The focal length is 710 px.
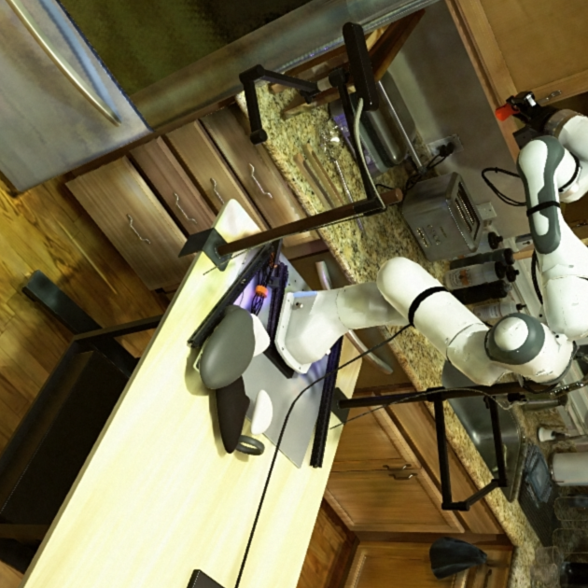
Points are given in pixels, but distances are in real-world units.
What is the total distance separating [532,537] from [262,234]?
2.026 meters

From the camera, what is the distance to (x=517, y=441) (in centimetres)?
307.8

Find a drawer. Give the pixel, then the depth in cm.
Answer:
(203, 168), 212.9 cm

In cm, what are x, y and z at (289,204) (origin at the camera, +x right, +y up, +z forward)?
(-1.2, 26.5, 209.9)

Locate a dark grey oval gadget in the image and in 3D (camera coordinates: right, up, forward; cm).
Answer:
(224, 371), at (-15.1, -17.0, 153.7)

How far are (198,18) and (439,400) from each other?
3.603ft

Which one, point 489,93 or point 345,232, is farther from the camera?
point 345,232

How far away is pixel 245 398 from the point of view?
1.609m

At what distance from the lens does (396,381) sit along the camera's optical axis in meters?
2.465

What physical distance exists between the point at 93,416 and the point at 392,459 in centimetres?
140.1

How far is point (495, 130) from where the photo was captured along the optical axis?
2392mm

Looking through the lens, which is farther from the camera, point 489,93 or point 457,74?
point 457,74

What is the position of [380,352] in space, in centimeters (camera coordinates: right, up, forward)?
(29.2, -19.7, 239.1)

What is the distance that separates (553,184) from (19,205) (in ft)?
5.483

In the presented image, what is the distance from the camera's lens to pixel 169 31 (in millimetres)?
1669

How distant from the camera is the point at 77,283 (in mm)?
2431

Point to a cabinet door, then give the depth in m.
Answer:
(371, 492), 2.989 m

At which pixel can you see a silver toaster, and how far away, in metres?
(454,216), 2.388 metres

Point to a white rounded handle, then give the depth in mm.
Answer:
[264, 422], 1615 mm

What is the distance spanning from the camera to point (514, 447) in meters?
3.070

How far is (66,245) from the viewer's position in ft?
7.956

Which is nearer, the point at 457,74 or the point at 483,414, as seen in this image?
the point at 457,74
